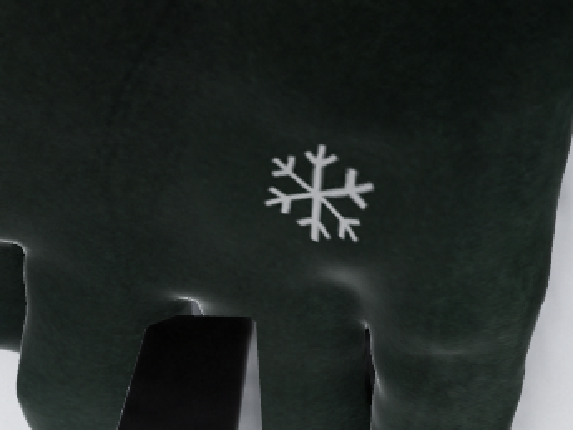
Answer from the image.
**Range to point x=228, y=236? Round it.**
It's about 5in away.

**When you look at this picture and think about how far things are from the camera, which would you say is nearer, point x=472, y=410 or point x=381, y=146?**
Point x=381, y=146 is closer.

**Depth estimate for point x=299, y=108, please. Round it.**
The depth is 4in.

**How long would a straight line from point x=472, y=410 to point x=160, y=351 be? Round it.**
That's roughly 3in.

**I'd like the distance from the camera to point x=324, y=30. Round it.**
About 4in from the camera.

**Distance between point x=228, y=236 and point x=381, y=146 please
Round it.**
About 1in, straight-line.

**Find the distance between point x=160, y=351 and the camera. Round it.**
It's about 3in away.

